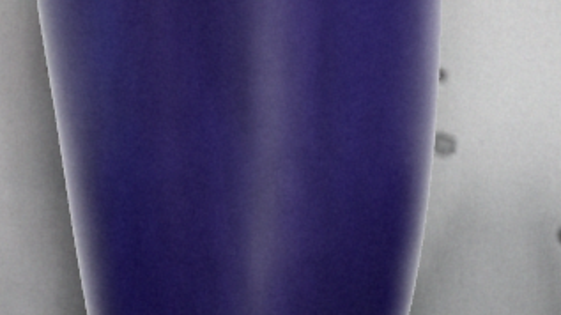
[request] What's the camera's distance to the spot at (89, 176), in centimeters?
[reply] I'd say 8.9 cm.
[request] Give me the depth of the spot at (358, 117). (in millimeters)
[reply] It's 87 mm away.
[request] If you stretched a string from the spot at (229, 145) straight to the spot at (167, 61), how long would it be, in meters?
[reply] Estimated: 0.007 m.
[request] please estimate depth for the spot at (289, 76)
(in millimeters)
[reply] Maybe 85 mm.
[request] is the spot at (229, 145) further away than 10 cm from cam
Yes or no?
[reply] no
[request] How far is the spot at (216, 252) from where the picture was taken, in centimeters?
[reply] Around 8.5 cm.
